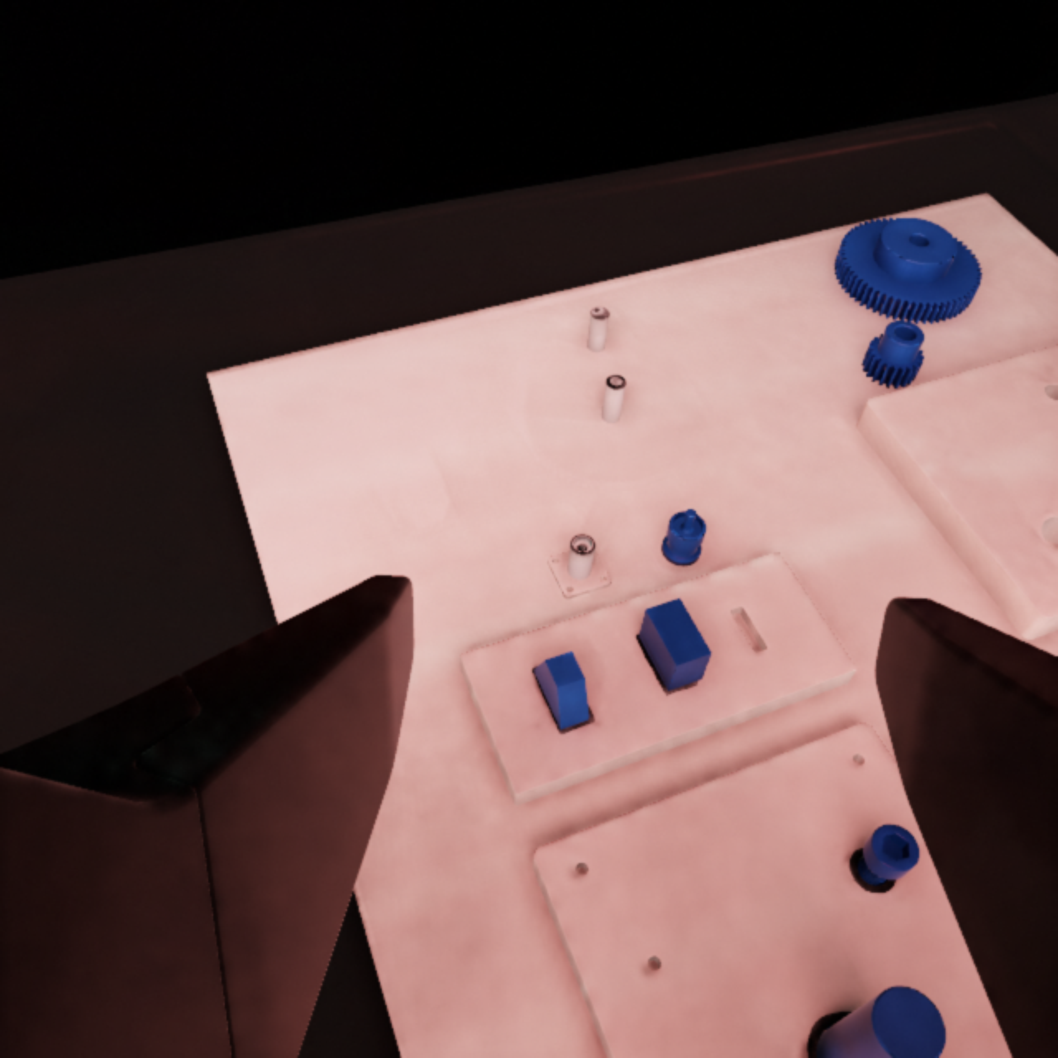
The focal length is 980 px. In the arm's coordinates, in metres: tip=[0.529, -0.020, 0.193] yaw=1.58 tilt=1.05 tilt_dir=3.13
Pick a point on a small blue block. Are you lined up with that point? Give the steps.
Small blue block: at (552, 678)
Going straight down, the gripper lands at: (550, 993)
Offset right in the picture ≈ -0.004 m
Offset up in the picture ≈ 0.079 m
Picture right, in the arm's axes = (cos(yaw), sin(yaw)) = (cos(1.58), sin(1.58)) = (-0.009, 1.000)
Picture up, in the arm's axes = (-sin(yaw), cos(yaw)) = (-1.000, -0.009)
Move = offset right * picture right + offset up * picture up = -0.004 * (-0.009, 1.000) + 0.079 * (-1.000, -0.009) = (-0.079, -0.005) m
Target = tip + move = (0.529, -0.020) + (-0.079, -0.005) = (0.450, -0.025) m
Length of the move = sqrt((-0.079)^2 + (-0.005)^2) = 0.079 m
Lined up (within 0.02 m)? 0.079 >= 0.02, so no
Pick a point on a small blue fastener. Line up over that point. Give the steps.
Small blue fastener: at (880, 853)
Going straight down, the gripper lands at: (550, 993)
Offset right in the picture ≈ 0.083 m
Offset up in the picture ≈ 0.034 m
Picture right, in the arm's axes = (cos(yaw), sin(yaw)) = (cos(1.58), sin(1.58)) = (-0.009, 1.000)
Picture up, in the arm's axes = (-sin(yaw), cos(yaw)) = (-1.000, -0.009)
Move = offset right * picture right + offset up * picture up = 0.083 * (-0.009, 1.000) + 0.034 * (-1.000, -0.009) = (-0.035, 0.083) m
Target = tip + move = (0.529, -0.020) + (-0.035, 0.083) = (0.494, 0.063) m
Length of the move = sqrt((-0.035)^2 + 0.083^2) = 0.090 m
Lined up before the move (within 0.02 m)? 0.090 >= 0.02, so no
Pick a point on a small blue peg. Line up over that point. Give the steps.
Small blue peg: at (688, 528)
Going straight down, the gripper lands at: (550, 993)
Offset right in the picture ≈ 0.039 m
Offset up in the picture ≈ 0.146 m
Picture right, in the arm's axes = (cos(yaw), sin(yaw)) = (cos(1.58), sin(1.58)) = (-0.009, 1.000)
Picture up, in the arm's axes = (-sin(yaw), cos(yaw)) = (-1.000, -0.009)
Move = offset right * picture right + offset up * picture up = 0.039 * (-0.009, 1.000) + 0.146 * (-1.000, -0.009) = (-0.146, 0.038) m
Target = tip + move = (0.529, -0.020) + (-0.146, 0.038) = (0.383, 0.018) m
Length of the move = sqrt((-0.146)^2 + 0.038^2) = 0.151 m
Lined up before the move (within 0.02 m)? 0.151 >= 0.02, so no
